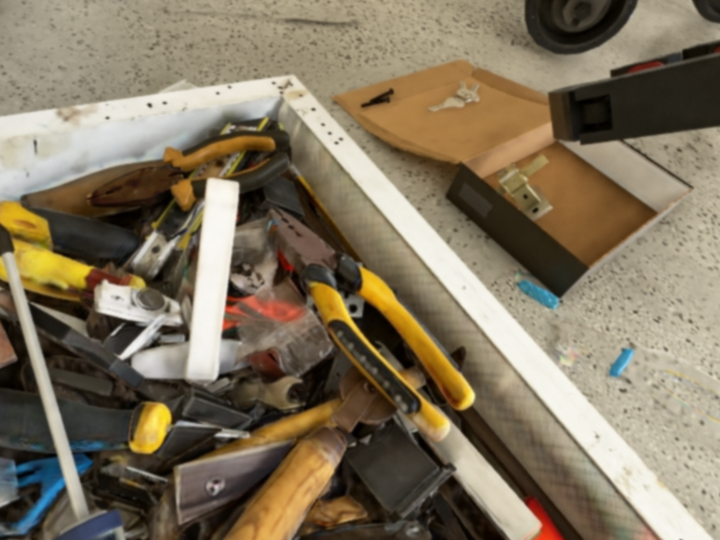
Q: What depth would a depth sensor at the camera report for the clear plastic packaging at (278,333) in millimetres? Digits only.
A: 269
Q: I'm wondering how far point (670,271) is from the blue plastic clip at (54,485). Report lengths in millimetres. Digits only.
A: 515
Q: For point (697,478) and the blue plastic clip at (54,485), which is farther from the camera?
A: point (697,478)
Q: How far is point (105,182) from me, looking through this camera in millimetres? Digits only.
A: 305
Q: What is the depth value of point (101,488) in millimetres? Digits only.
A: 210
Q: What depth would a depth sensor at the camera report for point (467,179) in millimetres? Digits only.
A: 429
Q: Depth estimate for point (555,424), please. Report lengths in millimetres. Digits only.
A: 245
